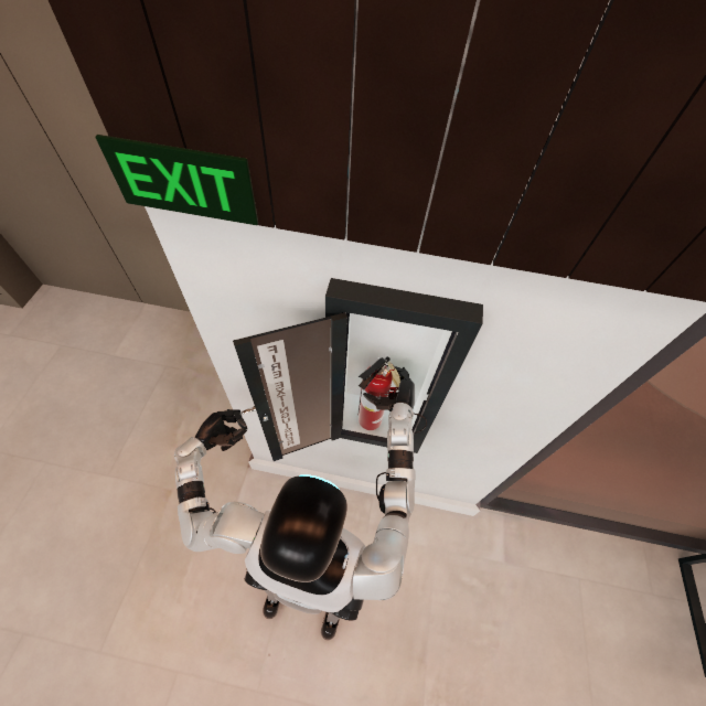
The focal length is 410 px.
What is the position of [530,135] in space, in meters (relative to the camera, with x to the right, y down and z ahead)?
(0.219, -0.269, 0.507)

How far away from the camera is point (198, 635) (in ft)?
5.106

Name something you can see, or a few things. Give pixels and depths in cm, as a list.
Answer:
- extinguisher cabinet door (281, 373): 88.8 cm

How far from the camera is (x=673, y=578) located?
1749 mm

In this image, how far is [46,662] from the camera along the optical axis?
1.490 m

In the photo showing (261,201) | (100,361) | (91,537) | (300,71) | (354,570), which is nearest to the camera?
(300,71)

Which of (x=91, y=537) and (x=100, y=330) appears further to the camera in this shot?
(x=100, y=330)

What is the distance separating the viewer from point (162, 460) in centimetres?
191.8

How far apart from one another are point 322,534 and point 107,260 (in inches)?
84.96

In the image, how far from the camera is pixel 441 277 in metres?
0.742

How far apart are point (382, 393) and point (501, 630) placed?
4.003 feet

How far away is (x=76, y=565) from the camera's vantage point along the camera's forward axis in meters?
1.665

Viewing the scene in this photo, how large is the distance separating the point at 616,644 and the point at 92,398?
100.83 inches

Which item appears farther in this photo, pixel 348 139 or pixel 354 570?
pixel 354 570

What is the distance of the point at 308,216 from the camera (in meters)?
0.674

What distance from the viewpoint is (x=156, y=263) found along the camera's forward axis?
2104 mm

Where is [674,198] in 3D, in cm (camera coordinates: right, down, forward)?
(42.0, -20.2, 53.6)

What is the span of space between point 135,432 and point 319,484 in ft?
5.591
